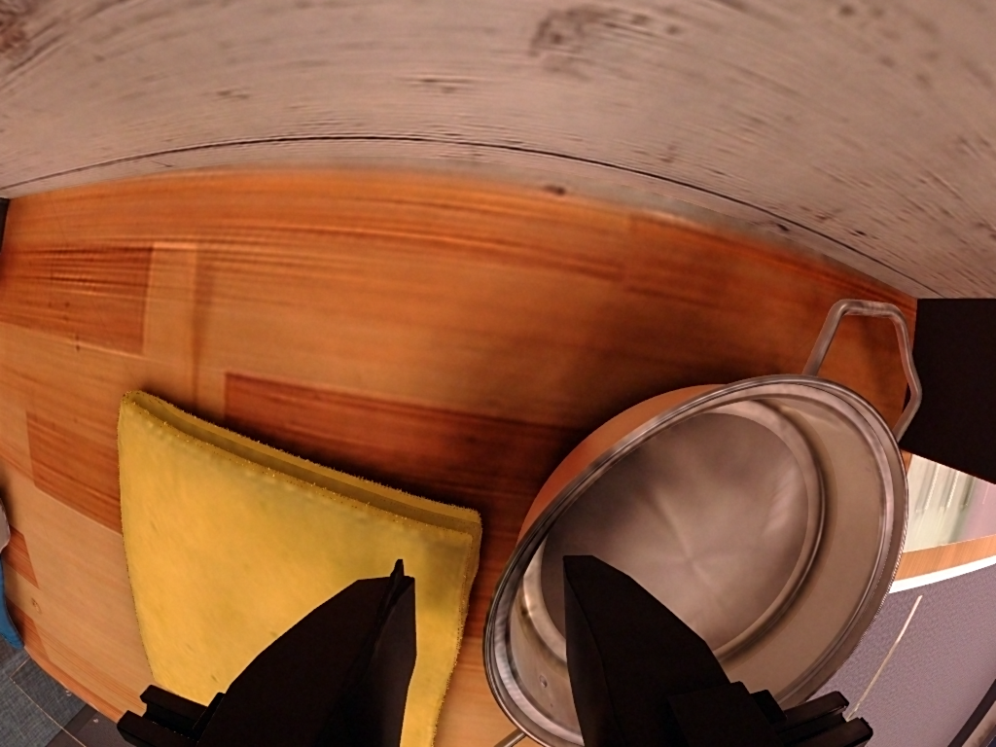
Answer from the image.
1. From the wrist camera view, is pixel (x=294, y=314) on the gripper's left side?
Yes
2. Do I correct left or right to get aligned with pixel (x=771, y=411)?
right
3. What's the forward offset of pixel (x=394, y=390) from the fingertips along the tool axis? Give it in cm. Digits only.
2.2
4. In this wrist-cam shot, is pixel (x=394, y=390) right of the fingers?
No
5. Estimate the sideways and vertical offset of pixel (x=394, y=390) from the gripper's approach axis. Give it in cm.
left: 2.1 / up: 4.1
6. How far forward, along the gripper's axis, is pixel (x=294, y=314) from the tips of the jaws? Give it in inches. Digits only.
0.9
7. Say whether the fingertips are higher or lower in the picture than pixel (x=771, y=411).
Lower
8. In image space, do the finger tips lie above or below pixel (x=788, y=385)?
Below
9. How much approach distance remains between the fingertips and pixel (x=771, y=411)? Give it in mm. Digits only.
20
